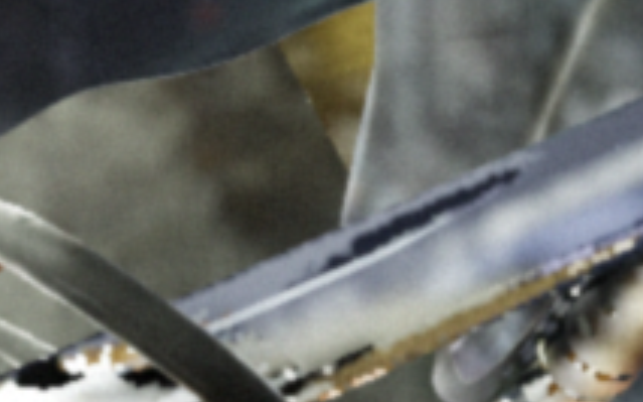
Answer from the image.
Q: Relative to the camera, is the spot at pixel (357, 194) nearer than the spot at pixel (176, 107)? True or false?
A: True
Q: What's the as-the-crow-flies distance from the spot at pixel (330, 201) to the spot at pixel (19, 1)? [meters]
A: 0.224 m
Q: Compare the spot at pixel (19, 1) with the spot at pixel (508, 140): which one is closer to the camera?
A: The spot at pixel (508, 140)
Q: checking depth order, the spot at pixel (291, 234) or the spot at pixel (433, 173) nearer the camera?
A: The spot at pixel (433, 173)
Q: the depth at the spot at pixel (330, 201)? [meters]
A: 0.630 m
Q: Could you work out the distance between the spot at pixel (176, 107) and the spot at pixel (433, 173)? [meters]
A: 0.243 m
